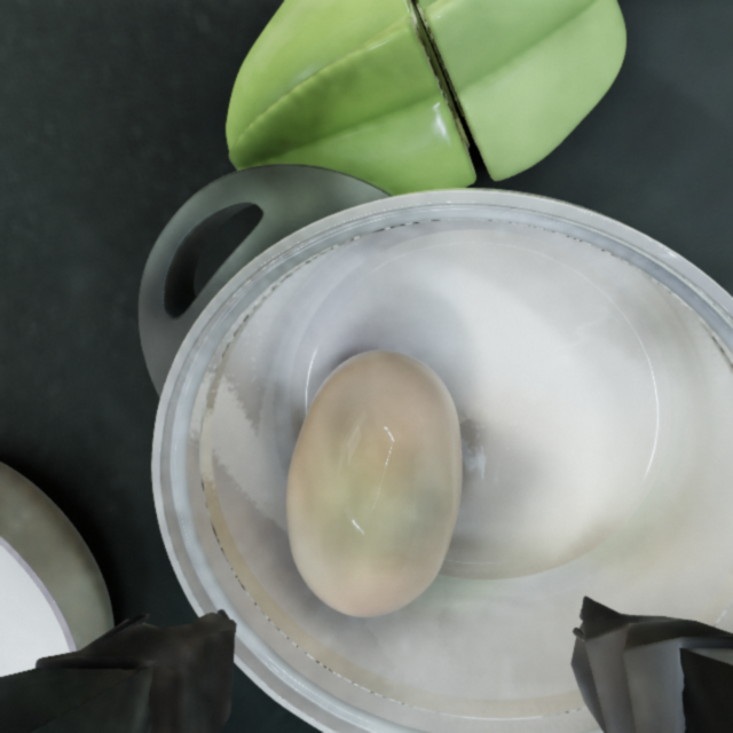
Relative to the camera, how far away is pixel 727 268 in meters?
0.138

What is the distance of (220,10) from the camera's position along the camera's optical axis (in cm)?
14.5

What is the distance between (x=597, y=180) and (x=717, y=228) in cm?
2.8

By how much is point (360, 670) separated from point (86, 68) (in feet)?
0.532

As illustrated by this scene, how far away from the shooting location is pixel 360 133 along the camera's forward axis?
0.114 meters

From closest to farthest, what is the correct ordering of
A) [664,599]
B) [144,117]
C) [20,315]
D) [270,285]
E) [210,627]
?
1. [210,627]
2. [270,285]
3. [664,599]
4. [144,117]
5. [20,315]

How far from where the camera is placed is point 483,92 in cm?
10.6

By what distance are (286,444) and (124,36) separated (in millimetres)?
111

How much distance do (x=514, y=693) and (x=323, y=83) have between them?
0.133m

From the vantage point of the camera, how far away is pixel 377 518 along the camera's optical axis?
12.7 cm

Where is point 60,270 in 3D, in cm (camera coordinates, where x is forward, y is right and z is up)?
(17.5, -8.7, 2.7)

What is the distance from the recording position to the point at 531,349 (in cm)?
15.0

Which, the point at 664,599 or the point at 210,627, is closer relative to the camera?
the point at 210,627

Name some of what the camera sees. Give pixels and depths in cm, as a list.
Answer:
- toy egg (386, 486): 12.6 cm

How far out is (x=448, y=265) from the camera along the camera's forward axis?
0.486ft

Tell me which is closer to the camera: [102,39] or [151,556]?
[102,39]

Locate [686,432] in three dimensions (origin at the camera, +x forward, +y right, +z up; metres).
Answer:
(0.144, 0.075, -0.015)

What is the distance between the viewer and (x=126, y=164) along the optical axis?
16.1 cm
